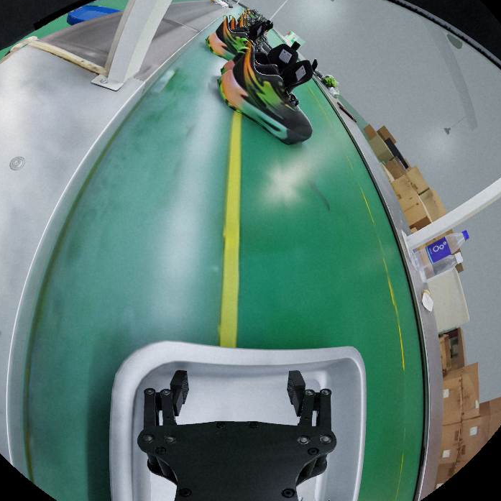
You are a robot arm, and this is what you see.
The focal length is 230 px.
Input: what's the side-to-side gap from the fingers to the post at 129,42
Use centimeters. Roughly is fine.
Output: Left 13 cm
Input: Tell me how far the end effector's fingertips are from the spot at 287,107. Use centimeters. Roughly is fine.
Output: 44 cm
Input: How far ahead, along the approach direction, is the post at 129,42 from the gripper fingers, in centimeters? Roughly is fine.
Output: 4 cm
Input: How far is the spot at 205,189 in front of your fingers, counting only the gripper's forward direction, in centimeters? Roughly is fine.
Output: 13 cm
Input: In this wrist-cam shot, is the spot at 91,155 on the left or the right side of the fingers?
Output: Left
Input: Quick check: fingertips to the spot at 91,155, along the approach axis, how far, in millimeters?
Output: 38 mm
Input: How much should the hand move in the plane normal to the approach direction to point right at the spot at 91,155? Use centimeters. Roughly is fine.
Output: Left 14 cm, then up 18 cm
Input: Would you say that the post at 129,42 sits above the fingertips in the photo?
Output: Yes
